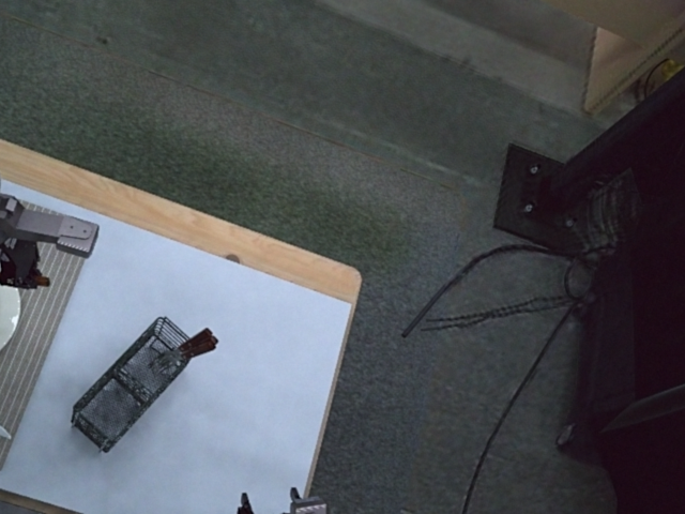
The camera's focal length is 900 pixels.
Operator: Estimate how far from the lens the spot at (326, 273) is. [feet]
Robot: 5.8 feet
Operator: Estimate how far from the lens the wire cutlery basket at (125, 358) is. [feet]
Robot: 4.8 feet
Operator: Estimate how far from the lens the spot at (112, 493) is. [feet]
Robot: 4.8 feet
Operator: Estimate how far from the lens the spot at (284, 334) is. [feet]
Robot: 5.4 feet
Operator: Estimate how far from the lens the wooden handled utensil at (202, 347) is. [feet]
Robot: 4.6 feet
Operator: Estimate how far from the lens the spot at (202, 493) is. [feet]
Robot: 5.0 feet
